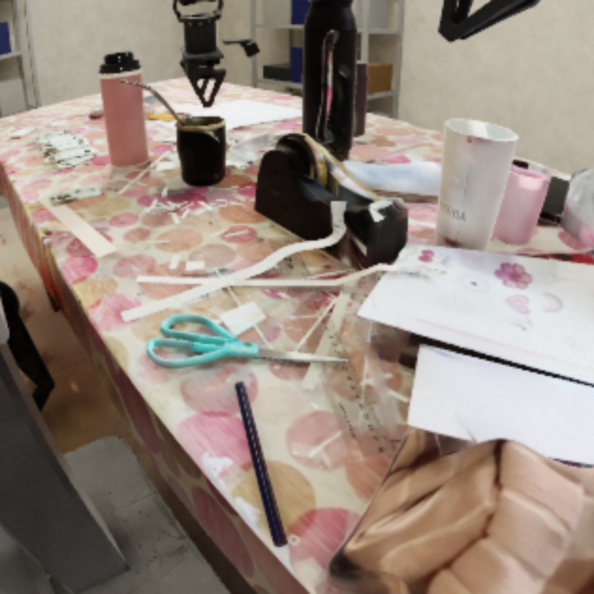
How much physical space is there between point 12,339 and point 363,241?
0.993 meters

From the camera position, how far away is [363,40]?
2323mm

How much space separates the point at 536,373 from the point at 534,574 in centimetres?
19.6

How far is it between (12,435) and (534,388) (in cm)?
49.2

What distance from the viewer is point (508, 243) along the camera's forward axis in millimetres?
539

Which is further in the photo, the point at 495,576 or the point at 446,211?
the point at 446,211

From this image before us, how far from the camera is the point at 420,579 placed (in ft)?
0.572

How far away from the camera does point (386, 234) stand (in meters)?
0.472

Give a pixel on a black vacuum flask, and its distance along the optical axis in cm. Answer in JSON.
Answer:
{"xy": [320, 32], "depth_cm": 61.8}

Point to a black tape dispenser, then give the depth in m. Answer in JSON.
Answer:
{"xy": [307, 181], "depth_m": 0.508}

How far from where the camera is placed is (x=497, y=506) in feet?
0.653

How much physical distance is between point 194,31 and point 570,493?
0.781 meters

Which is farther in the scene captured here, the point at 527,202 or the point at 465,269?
the point at 527,202

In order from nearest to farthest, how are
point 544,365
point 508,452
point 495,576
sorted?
1. point 495,576
2. point 508,452
3. point 544,365

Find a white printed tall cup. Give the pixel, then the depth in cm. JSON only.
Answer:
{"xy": [472, 196], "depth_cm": 45.4}

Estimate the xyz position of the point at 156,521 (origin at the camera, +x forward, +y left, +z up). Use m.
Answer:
(0.749, 0.254, -0.424)

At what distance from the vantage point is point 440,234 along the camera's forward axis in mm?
508

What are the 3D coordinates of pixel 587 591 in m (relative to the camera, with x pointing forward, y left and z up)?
(0.154, -0.139, -0.143)

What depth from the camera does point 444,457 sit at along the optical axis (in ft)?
0.790

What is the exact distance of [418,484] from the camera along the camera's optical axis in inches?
9.19

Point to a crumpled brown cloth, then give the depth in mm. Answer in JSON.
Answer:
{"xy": [478, 583], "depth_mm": 168}
